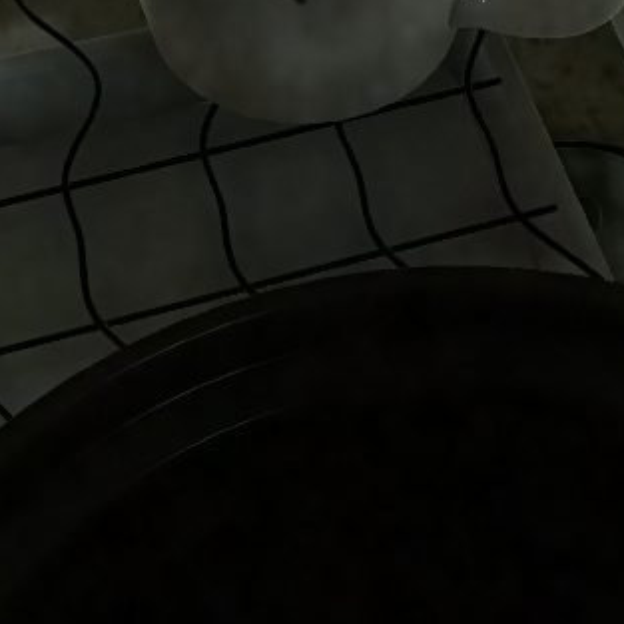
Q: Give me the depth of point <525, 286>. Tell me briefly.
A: In camera coordinates, point <525, 286> has a depth of 96 millimetres.
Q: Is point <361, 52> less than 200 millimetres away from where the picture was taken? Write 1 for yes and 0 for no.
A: 0
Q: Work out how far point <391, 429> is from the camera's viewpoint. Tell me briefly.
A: Seen from the camera, point <391, 429> lies at a depth of 102 millimetres.
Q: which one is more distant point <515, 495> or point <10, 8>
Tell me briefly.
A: Out of point <515, 495> and point <10, 8>, the one further from the camera is point <10, 8>.
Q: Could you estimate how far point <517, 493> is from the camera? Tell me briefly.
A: Seen from the camera, point <517, 493> lies at a depth of 108 millimetres.
